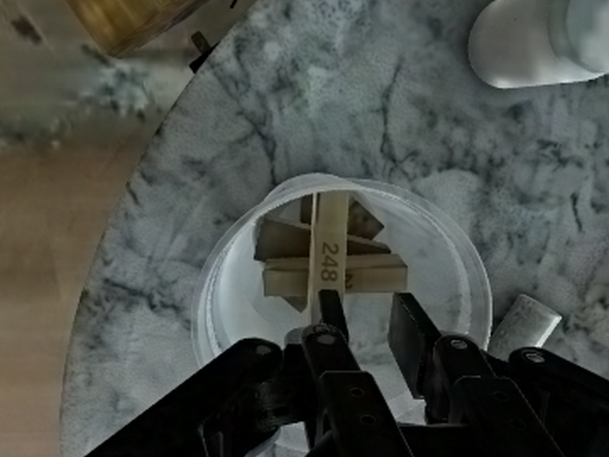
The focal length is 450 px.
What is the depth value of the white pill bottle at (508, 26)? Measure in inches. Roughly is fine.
9 inches.
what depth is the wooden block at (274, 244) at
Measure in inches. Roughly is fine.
10 inches.
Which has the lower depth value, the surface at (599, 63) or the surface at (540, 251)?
The surface at (599, 63).
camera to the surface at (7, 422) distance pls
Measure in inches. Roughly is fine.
46 inches.
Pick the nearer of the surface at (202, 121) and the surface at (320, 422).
The surface at (320, 422).
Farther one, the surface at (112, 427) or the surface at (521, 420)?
The surface at (112, 427).
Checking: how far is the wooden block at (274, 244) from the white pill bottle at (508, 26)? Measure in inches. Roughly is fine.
6 inches.
